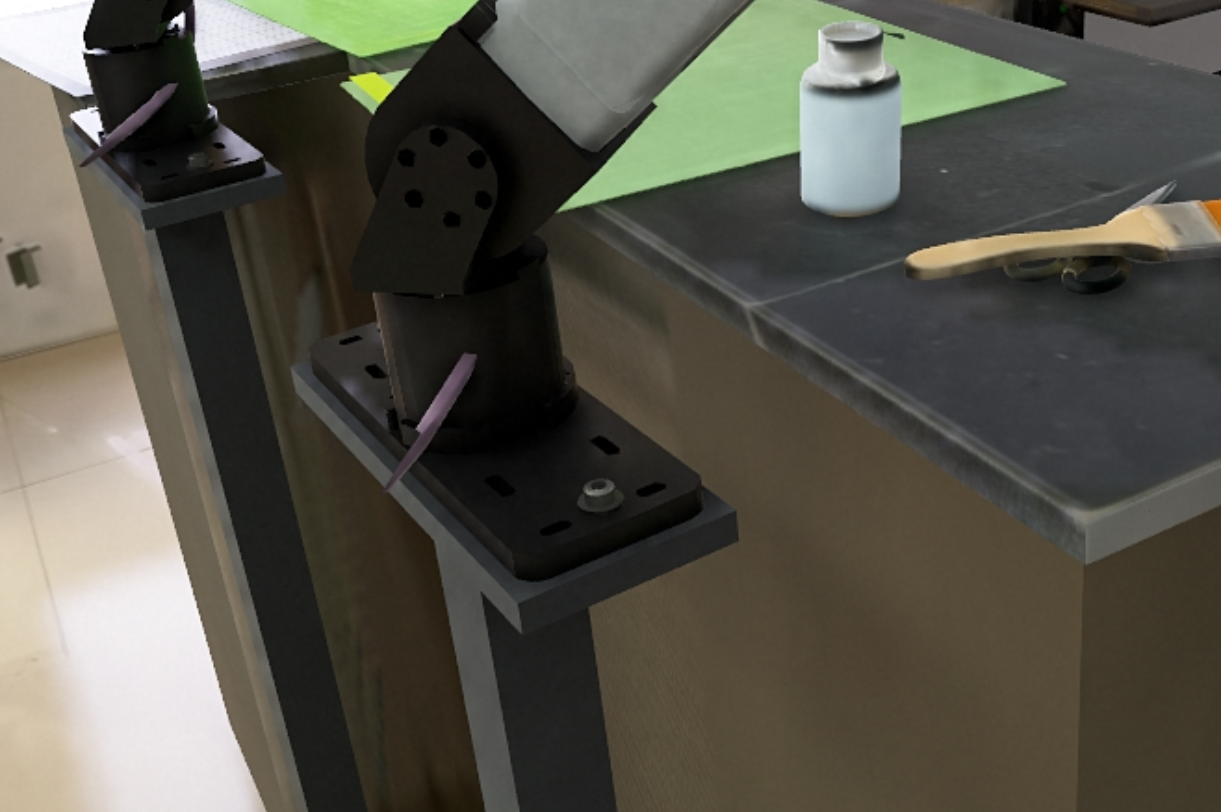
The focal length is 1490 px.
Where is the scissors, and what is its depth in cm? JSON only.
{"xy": [1119, 275], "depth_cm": 63.1}
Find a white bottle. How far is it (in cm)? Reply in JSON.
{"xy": [847, 112], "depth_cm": 70.6}
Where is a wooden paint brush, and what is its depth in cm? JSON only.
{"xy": [1220, 234], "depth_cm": 63.0}
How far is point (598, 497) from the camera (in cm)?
46.9
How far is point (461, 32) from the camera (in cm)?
44.6
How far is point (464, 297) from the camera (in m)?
0.493
